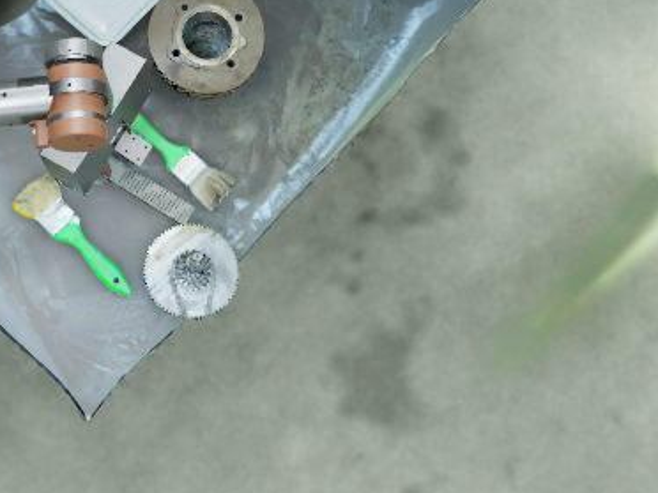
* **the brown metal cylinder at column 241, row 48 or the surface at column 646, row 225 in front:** The brown metal cylinder at column 241, row 48.
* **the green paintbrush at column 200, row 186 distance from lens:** 2.0 m.
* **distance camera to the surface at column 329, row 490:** 2.7 m.
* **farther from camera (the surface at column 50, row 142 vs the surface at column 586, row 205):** The surface at column 586, row 205.
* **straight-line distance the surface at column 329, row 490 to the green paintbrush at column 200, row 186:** 0.8 m.
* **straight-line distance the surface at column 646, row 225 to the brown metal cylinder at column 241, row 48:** 1.1 m.
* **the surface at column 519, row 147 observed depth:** 2.8 m.
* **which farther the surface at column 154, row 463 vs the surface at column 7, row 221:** The surface at column 154, row 463.
